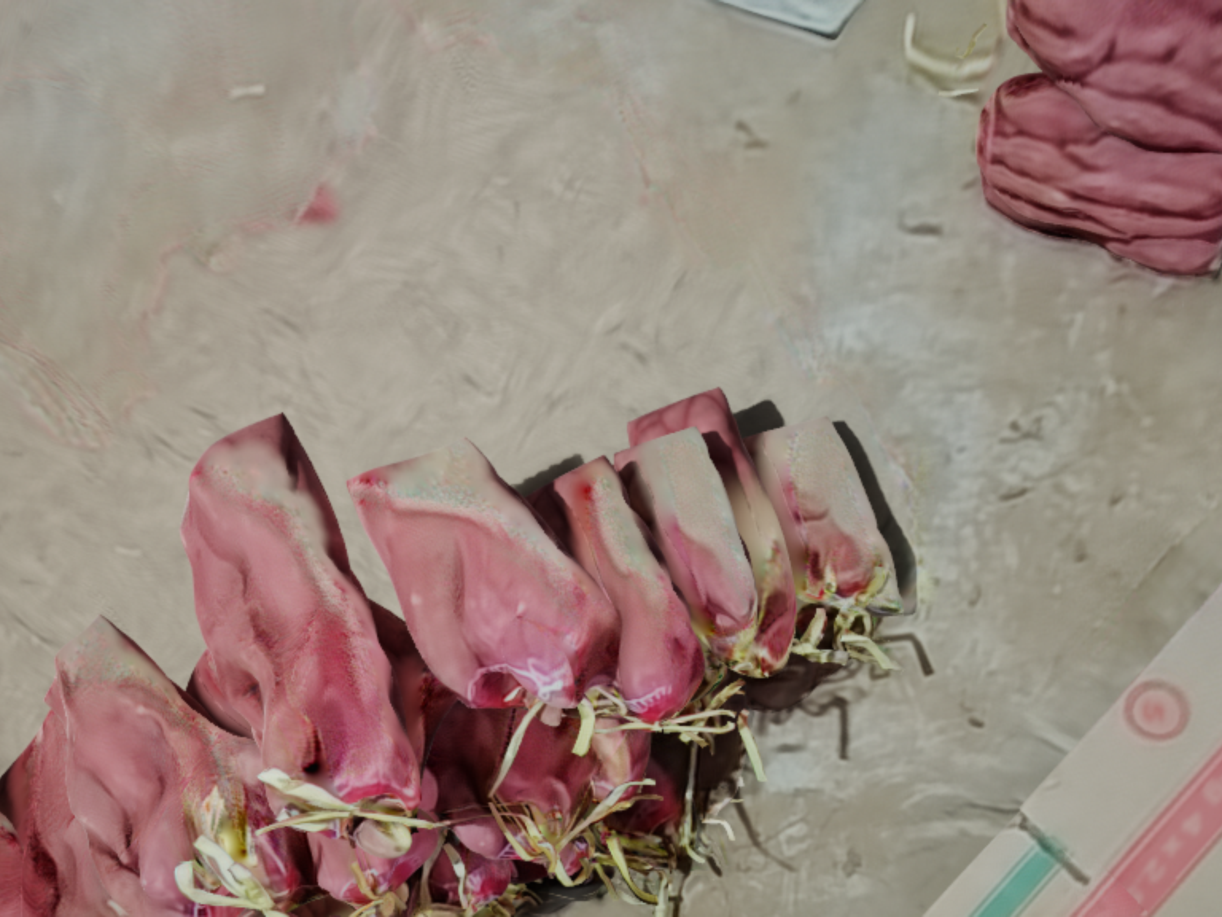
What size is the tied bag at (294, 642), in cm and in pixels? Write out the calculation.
Actual size ≈ 38.8 cm
Edges: (237, 430), (350, 846)
Size in the image = √((350 − 237)² + (846 − 430)²) = 431 px
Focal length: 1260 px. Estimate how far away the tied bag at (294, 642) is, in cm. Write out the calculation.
Depth = focal length × actual size / size in the image = 1260 × 38.8 / 431 = 113.4 cm
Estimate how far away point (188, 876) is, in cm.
101.0
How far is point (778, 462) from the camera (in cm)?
148.0
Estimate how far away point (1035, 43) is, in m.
1.475
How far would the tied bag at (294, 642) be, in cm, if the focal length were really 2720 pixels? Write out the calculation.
Depth = focal length × actual size / size in the image = 2720 × 38.8 / 431 = 244.9 cm
